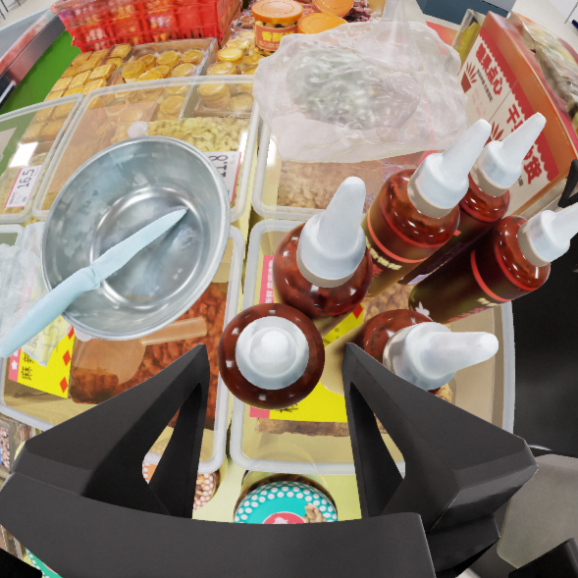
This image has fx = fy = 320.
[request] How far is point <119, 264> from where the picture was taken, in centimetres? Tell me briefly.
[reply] The range from the camera to point <119, 264> is 25.5 cm.
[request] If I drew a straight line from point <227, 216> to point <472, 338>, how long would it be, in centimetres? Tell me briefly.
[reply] A string stretched from point <227, 216> to point <472, 338> would measure 20.8 cm.
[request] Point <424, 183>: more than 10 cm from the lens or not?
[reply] yes
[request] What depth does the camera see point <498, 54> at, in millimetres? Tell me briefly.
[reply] Measured from the camera, point <498, 54> is 1110 mm away.
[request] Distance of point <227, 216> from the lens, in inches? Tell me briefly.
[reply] The distance between the lens and point <227, 216> is 9.7 in.
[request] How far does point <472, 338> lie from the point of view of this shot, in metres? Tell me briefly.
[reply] The camera is separated from point <472, 338> by 0.081 m.
